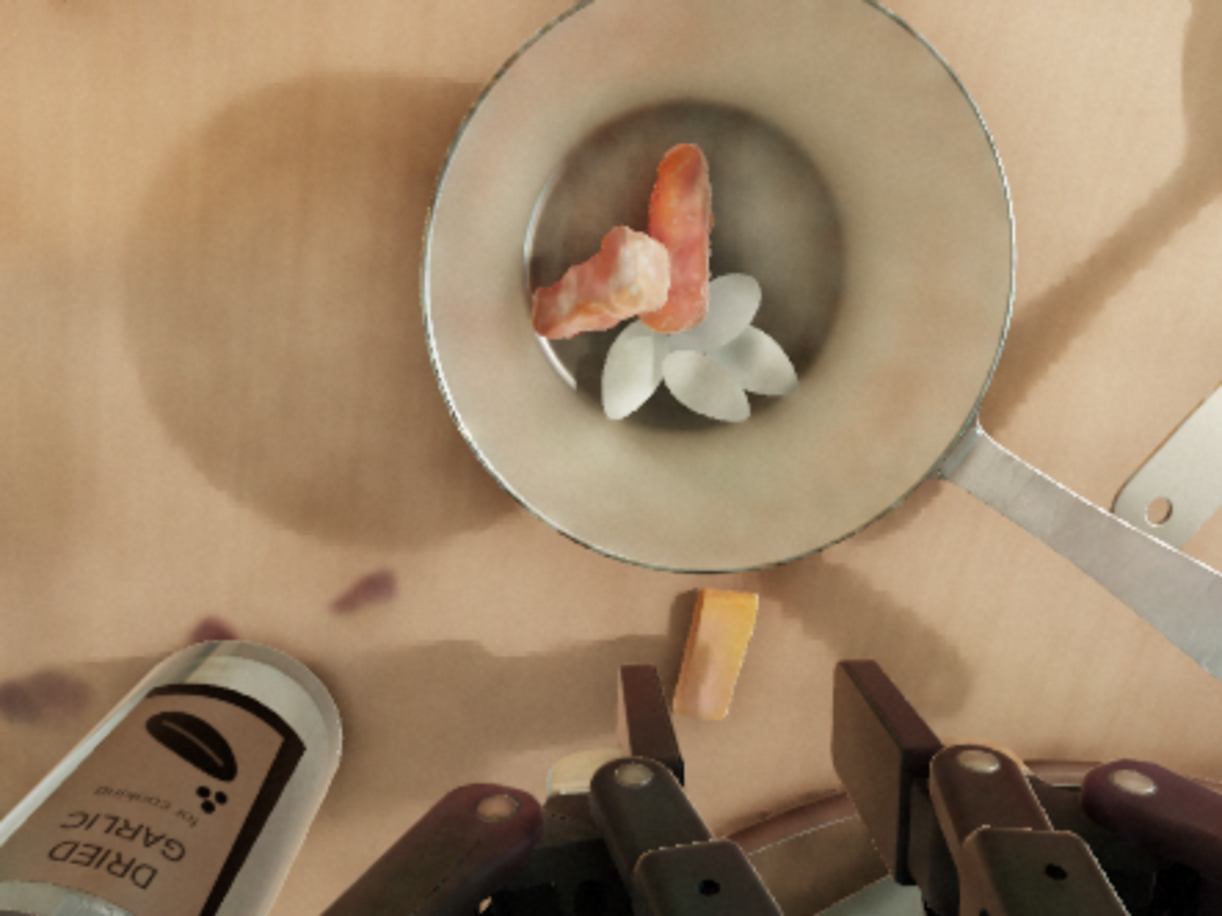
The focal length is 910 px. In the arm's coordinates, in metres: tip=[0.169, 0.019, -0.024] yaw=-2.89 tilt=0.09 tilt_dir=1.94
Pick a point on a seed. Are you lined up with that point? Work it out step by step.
Seed: pixel (735, 310)
Spot straight below the gripper: (722, 653)
Error right in the picture ≈ -0.002 m
Error up in the picture ≈ 0.070 m
Picture right, in the arm's axes = (cos(yaw), sin(yaw)) = (cos(-2.89), sin(-2.89)) = (-0.969, -0.249)
Picture up, in the arm's axes = (-sin(yaw), cos(yaw)) = (0.249, -0.969)
Move = error right · picture right + error up · picture up = -0.002 · (-0.969, -0.249) + 0.070 · (0.249, -0.969) = (0.019, -0.067) m
Target = tip + move = (0.169, 0.019) + (0.019, -0.067) = (0.188, -0.048) m
Length of the move = √(0.019² + (-0.067)²) = 0.070 m
Lined up (within 0.02 m)? 0.070 ≥ 0.02, so no
